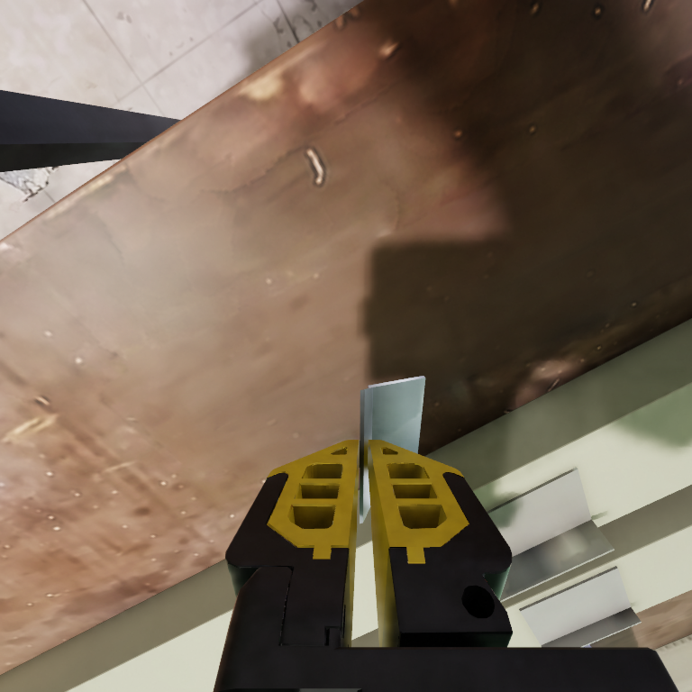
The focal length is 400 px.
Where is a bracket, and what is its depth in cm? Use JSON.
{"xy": [606, 595], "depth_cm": 26.6}
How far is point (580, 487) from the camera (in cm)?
21.3
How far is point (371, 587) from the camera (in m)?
0.23
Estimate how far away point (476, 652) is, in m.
0.06
